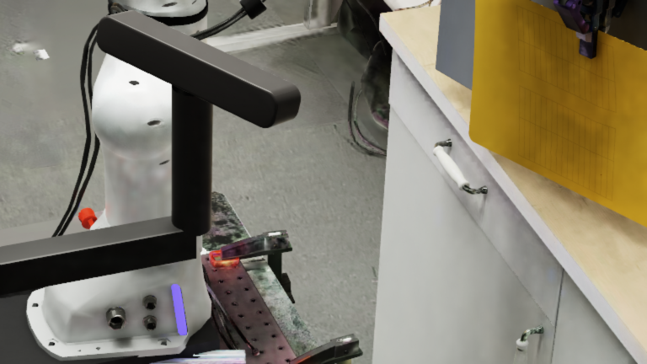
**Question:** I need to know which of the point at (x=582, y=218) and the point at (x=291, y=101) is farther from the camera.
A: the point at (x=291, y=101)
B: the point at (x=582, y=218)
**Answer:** B

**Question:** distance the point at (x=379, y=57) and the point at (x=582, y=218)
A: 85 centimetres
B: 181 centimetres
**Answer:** B

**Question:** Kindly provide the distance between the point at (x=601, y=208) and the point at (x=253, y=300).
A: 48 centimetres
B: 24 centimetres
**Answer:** A

